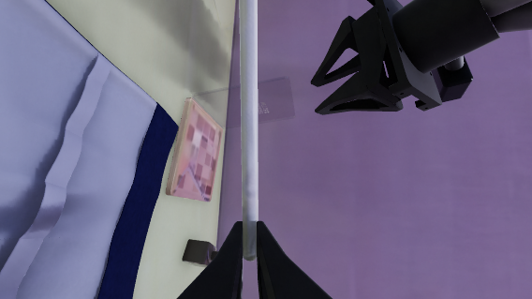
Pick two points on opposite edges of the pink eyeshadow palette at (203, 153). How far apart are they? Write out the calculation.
Actual size ≈ 13.8 cm
Endpoints: (193, 199), (218, 89)
Size in the image = √((218 − 193)² + (199 − 89)²) = 113 px
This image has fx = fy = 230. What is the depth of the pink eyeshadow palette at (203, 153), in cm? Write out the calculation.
Distance = focal length × actual size / size in the image = 230 × 13.8 / 113 = 28.1 cm
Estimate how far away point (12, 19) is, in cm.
11.0
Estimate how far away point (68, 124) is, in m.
0.13
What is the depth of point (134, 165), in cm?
19.1
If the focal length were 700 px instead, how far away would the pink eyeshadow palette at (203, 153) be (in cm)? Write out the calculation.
Distance = focal length × actual size / size in the image = 700 × 13.8 / 113 = 85.5 cm
